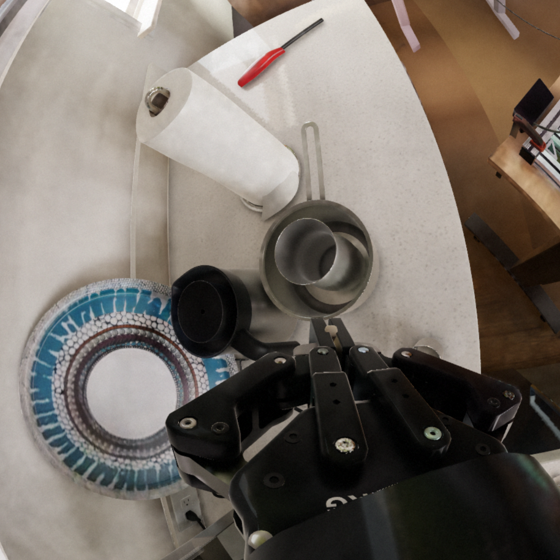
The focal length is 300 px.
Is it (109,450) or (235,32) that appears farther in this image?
(235,32)

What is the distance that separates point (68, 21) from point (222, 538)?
4.085ft

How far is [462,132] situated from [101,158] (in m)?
1.513

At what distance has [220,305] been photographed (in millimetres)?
393

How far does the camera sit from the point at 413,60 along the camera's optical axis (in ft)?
4.253

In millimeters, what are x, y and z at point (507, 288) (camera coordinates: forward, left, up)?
(1058, -995, -27)

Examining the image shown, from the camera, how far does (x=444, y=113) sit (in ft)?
4.009

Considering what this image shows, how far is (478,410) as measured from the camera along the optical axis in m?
0.081

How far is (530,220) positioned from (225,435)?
151.6 cm

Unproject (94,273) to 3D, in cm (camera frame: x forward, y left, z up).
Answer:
(54.1, 38.2, 1.7)

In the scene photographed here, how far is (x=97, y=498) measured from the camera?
0.410 m

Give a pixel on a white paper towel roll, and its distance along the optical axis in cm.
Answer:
[220,128], 36.6 cm

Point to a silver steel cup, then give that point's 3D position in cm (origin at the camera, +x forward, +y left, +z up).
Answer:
(306,244), at (44.1, -3.8, 5.3)

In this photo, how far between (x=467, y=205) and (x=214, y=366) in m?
1.263

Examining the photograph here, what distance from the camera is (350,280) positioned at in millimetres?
425

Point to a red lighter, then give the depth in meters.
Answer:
[251,75], 0.615 meters

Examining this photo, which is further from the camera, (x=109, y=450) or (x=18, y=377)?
(x=109, y=450)

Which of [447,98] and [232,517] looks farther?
[447,98]

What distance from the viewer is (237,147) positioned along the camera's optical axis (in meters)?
0.404

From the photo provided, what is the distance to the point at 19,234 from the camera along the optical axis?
39.8cm
